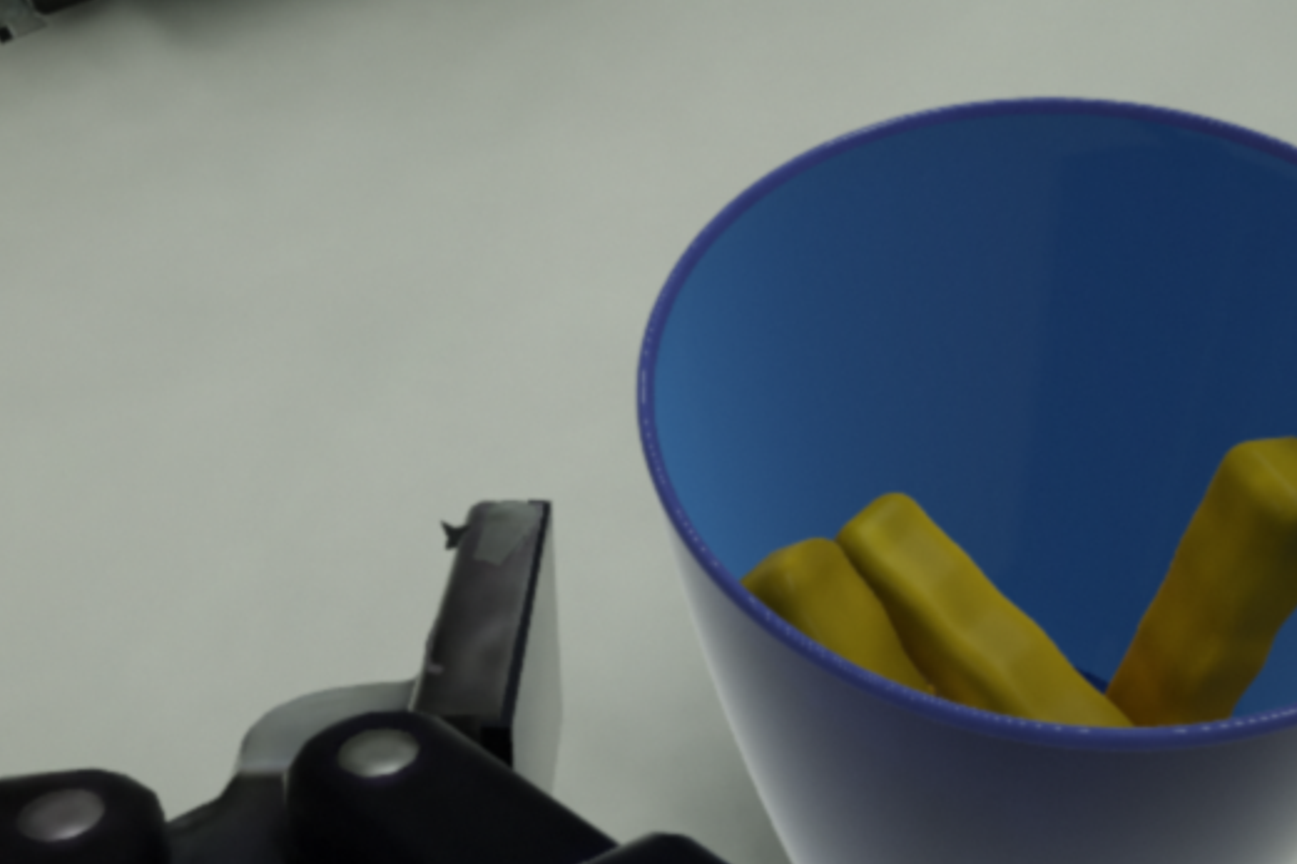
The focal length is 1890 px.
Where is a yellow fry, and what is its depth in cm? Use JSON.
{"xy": [1250, 509], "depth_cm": 18.9}
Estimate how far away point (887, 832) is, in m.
0.165
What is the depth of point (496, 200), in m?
0.315
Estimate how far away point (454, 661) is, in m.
0.131
